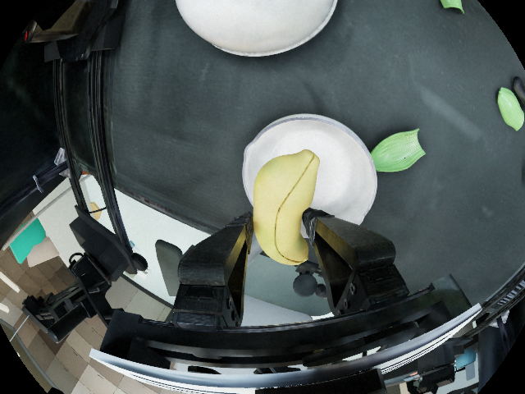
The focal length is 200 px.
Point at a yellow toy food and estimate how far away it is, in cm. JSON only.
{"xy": [278, 198], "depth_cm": 11.2}
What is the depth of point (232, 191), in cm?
22.5
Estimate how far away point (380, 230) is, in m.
0.198
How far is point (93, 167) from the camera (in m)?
0.291
